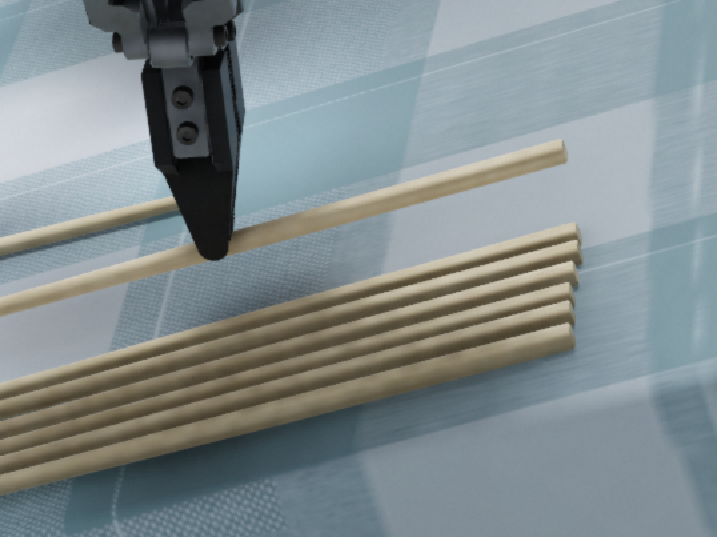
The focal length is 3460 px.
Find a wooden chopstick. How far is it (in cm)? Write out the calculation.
Location: (459, 183)
Opposite edges: (229, 243), (566, 150)
Span in pixels = √((566 − 229)² + (243 − 150)²) = 350 px
Real span ≈ 9.2 cm
Depth = focal length × real span ÷ span in pixels = 3460 × 9.2 ÷ 350 = 90.9 cm
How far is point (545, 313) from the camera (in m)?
0.843
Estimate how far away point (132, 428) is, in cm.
87.4
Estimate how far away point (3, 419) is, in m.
0.915
